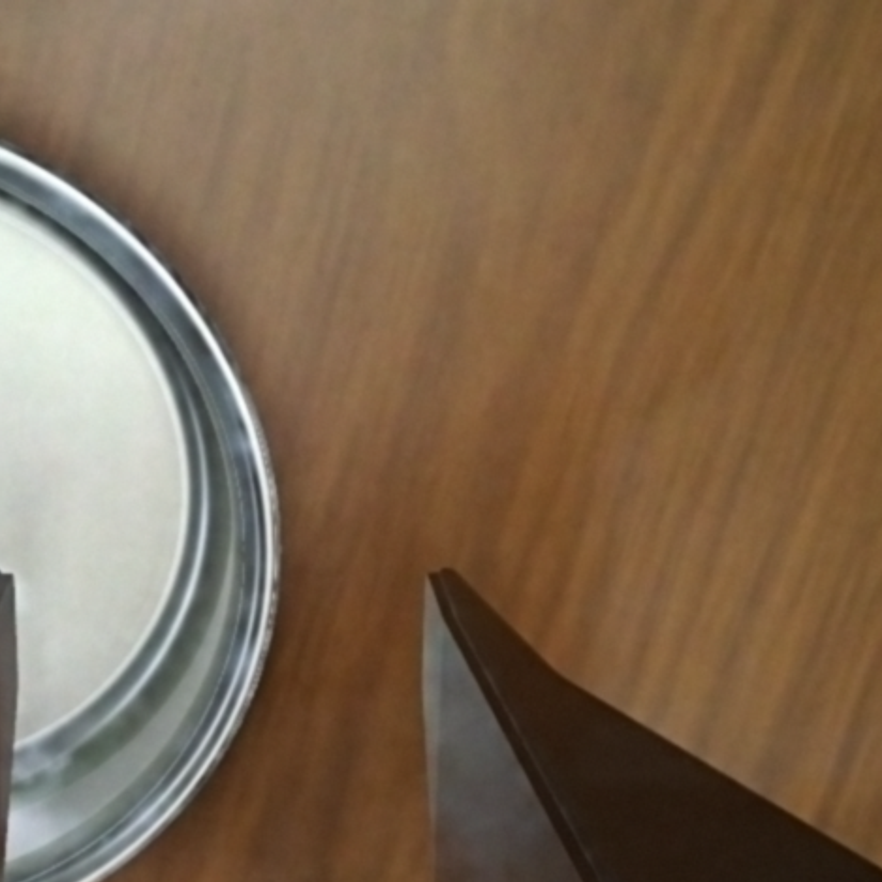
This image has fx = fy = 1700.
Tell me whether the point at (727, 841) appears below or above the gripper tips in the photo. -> Below
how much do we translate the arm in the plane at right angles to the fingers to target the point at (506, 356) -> 3.4 centimeters to the right, 1.5 centimeters up
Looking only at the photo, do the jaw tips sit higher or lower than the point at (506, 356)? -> Lower
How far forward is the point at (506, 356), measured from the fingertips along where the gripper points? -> About 5.7 centimeters
